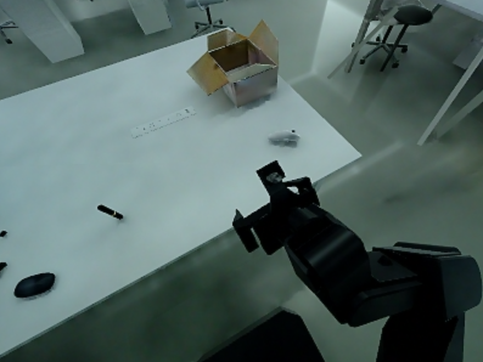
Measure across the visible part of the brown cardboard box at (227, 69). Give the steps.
Actual span ≈ 38.6 cm
Edge pixels: (197, 83), (278, 47)
Span in pixels = √((278 - 197)² + (83 - 47)²) = 89 px
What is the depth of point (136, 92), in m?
0.970
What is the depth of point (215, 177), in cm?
72.1
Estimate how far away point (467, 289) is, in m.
0.296
